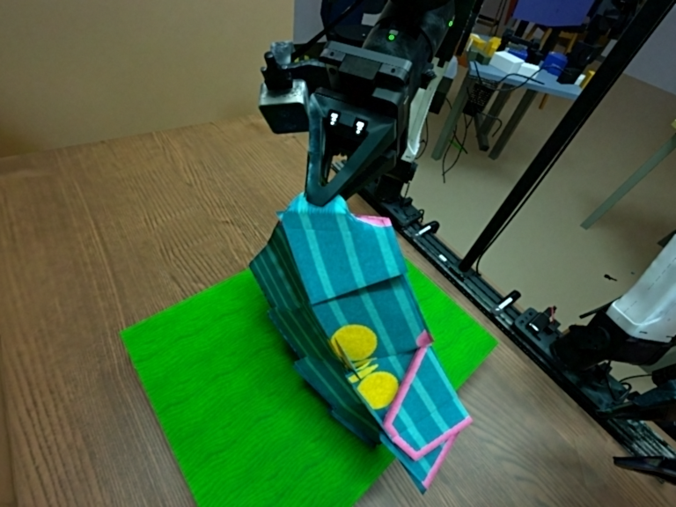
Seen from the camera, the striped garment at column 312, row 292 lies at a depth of 25 centimeters.
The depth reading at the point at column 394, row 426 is 29 centimeters.
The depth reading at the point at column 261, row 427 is 40 centimeters.
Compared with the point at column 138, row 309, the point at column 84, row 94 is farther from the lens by 19 centimeters.
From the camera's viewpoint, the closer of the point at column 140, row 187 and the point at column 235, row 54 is the point at column 140, row 187.
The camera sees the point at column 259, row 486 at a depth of 36 centimeters.
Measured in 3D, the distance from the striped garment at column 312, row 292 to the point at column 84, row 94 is 86 centimeters.
